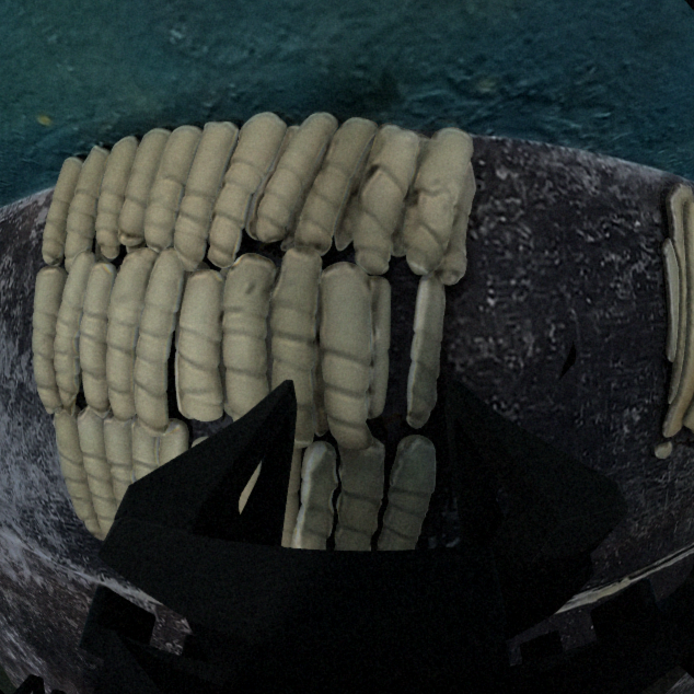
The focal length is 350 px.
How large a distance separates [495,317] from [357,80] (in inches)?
6.35

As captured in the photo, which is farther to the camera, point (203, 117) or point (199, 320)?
point (203, 117)

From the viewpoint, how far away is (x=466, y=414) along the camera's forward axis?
10.2cm

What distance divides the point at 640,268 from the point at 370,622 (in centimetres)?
27.3

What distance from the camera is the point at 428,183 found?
0.538ft

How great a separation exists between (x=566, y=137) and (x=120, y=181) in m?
0.312

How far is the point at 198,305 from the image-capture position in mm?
164

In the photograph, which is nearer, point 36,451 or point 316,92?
point 316,92

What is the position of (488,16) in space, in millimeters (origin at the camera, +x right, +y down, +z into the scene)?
(64, -154, 103)

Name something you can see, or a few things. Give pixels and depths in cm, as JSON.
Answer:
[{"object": "dough roll", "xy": [345, 308], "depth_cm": 16.1}]

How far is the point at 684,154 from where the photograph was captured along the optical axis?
0.535 ft

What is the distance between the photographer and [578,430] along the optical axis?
184 millimetres

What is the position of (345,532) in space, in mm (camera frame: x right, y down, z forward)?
(-2, 100, 172)

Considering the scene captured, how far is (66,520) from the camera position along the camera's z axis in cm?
19.7

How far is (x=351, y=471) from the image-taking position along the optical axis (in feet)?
0.567

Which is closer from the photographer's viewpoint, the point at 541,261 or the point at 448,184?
the point at 448,184

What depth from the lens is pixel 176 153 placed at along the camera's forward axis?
0.569 ft

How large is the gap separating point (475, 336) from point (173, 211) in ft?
0.621
